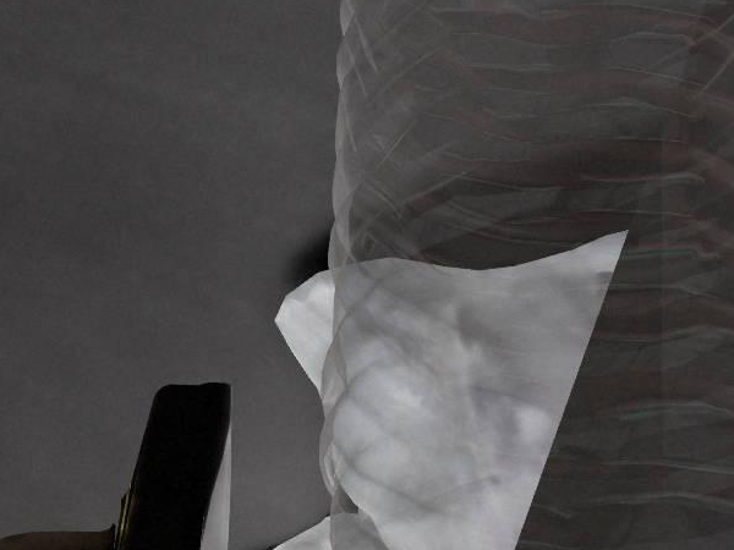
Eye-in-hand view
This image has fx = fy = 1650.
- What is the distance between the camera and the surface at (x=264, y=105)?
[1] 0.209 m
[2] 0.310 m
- [2] 0.310 m
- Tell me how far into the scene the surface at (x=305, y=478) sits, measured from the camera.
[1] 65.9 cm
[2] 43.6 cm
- [2] 43.6 cm
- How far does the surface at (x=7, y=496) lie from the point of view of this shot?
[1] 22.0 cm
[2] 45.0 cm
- [2] 45.0 cm
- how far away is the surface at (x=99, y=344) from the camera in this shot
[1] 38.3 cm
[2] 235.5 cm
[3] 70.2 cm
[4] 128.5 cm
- [1] 38.3 cm
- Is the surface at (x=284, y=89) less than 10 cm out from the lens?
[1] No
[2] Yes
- [1] No
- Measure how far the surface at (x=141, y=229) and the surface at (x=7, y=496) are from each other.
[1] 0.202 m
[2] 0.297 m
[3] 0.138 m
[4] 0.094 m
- [3] 0.138 m
